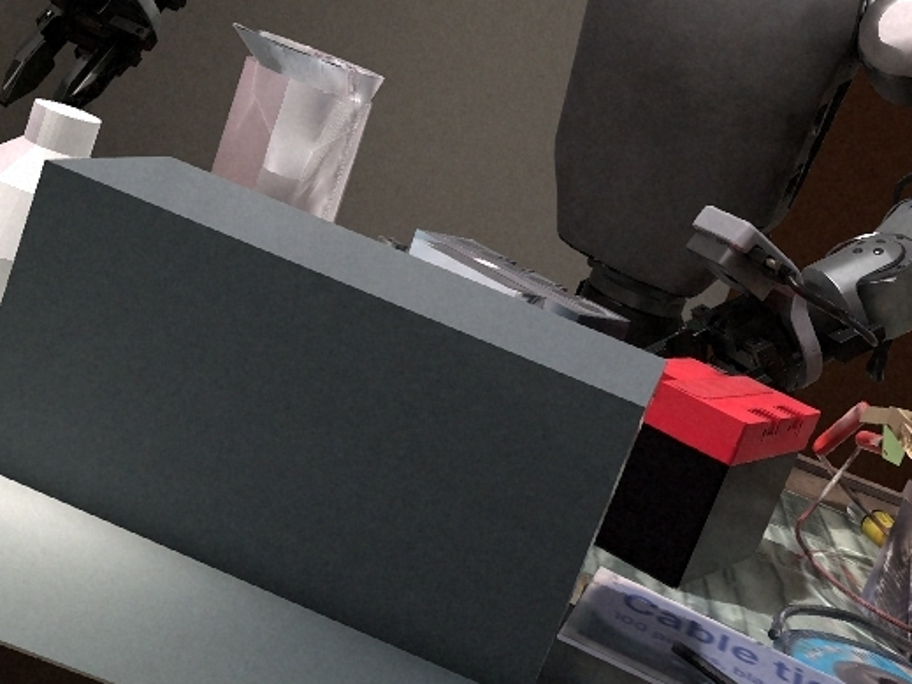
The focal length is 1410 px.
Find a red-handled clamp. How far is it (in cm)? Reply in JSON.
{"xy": [895, 436], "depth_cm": 72.7}
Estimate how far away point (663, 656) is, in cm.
54.6
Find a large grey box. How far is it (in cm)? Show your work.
Position in the image: (289, 329)
Edge pixels: (5, 289), (599, 532)
Size in the image = √((599 − 5)² + (532 − 289)²) = 642 px
True size ≈ 21.8 cm
Depth = focal length × true size ÷ size in the image = 1410 × 21.8 ÷ 642 = 47.9 cm
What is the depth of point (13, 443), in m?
0.487
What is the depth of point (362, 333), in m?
0.463
